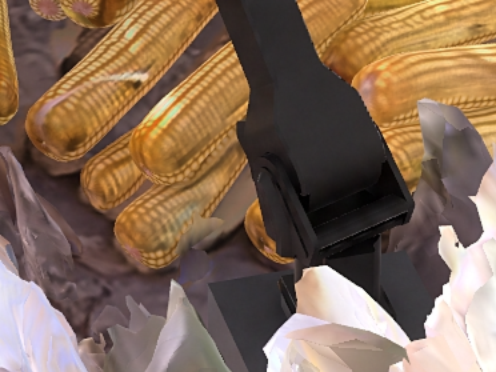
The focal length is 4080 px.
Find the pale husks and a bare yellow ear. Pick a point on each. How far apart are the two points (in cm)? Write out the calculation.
Pale husks: at (46, 262), depth ≈ 286.5 cm
Bare yellow ear: at (130, 59), depth ≈ 294.0 cm
Offset in the image plane ≈ 15.7 cm
Depth offset = 294.0 - 286.5 = 7.5 cm
Total distance = sqrt(offset in the image plane^2 + depth offset^2) = sqrt(15.7^2 + 7.5^2) = 17.4 cm
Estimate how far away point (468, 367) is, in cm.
216.7
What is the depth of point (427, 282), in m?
2.872
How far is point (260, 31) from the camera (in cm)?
262.5
